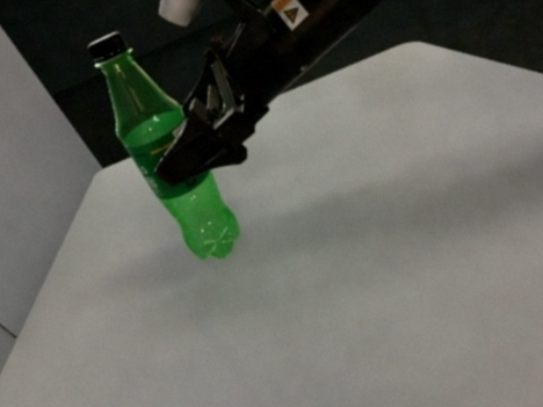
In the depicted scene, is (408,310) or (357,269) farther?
(357,269)

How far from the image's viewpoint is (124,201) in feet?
1.735

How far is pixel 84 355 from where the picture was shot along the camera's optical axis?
326 mm

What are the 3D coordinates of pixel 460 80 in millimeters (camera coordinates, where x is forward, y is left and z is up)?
(491, -261, 179)

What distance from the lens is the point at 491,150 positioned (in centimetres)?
37.2

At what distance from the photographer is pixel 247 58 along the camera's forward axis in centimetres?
23.5

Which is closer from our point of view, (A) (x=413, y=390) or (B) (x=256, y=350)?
(A) (x=413, y=390)

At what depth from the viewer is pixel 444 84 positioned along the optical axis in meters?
0.496

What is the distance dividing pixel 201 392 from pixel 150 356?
0.211 feet

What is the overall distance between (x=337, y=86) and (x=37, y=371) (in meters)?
0.586

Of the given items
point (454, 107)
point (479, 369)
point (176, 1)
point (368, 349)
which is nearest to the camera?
point (176, 1)

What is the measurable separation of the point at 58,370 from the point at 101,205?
28.3cm

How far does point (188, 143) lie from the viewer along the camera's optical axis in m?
0.243

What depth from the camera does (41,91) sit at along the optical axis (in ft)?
1.815

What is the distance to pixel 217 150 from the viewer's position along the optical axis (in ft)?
0.813

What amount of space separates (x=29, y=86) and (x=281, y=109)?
17.96 inches

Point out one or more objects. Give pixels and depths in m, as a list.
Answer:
- green bottle (188, 204): 0.310 m

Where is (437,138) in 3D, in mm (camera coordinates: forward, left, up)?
(411, -189, 80)
